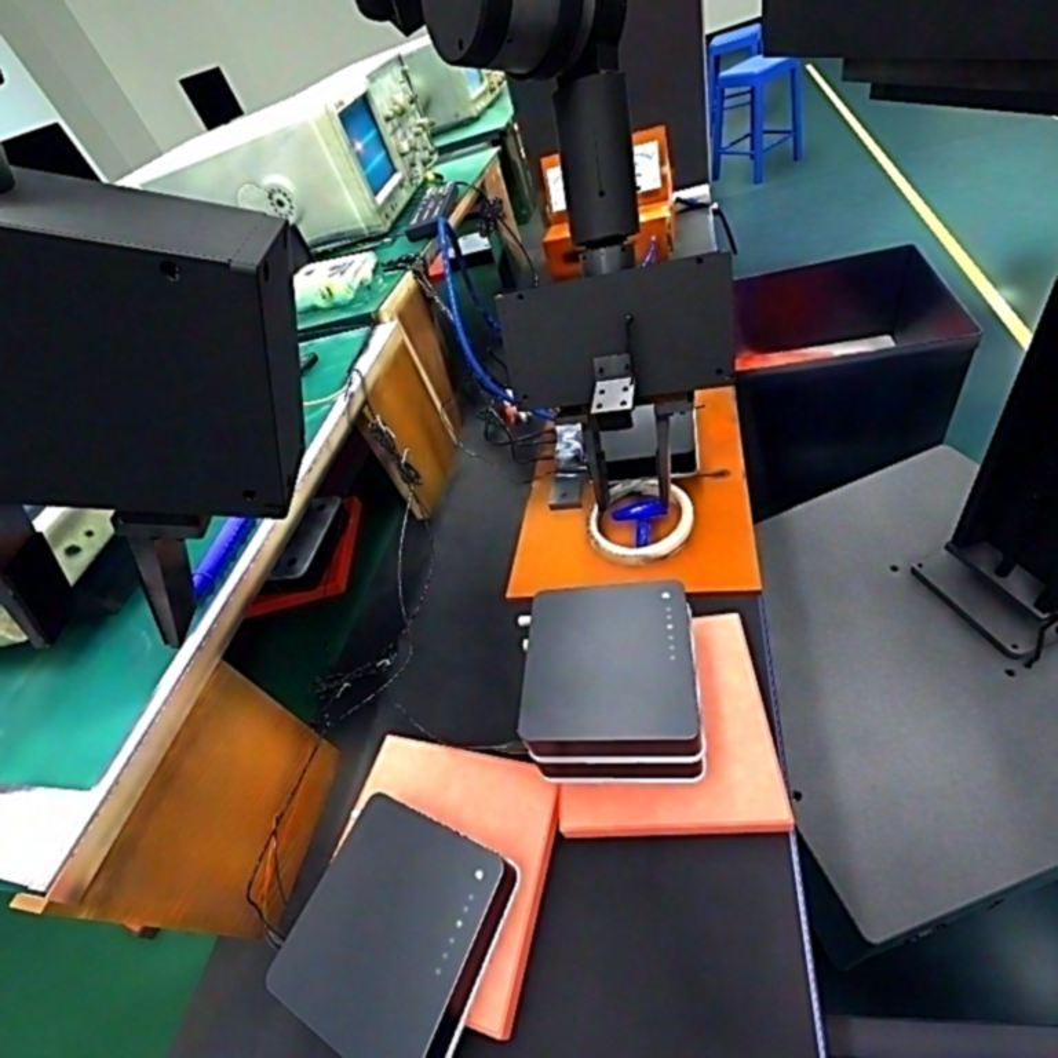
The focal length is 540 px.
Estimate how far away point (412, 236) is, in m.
0.67
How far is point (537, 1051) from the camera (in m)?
0.28
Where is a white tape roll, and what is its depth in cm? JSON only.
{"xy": [678, 536], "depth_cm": 45.7}
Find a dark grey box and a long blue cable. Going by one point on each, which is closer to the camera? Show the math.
Dark grey box: at (411, 936), depth: about 29.2 cm
Long blue cable: at (452, 295), depth: about 56.6 cm
Compare the depths: 29.2 < 56.6
Answer: dark grey box
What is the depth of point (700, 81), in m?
0.93
